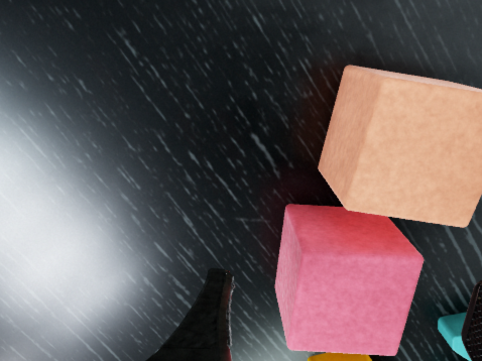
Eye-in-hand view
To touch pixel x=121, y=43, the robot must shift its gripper 6.7 cm left, 6.9 cm up and 3.6 cm forward.
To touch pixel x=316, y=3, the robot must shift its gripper 0.9 cm left, 8.0 cm up and 3.5 cm forward.
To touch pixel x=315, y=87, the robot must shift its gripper 0.7 cm left, 5.6 cm up and 3.5 cm forward.
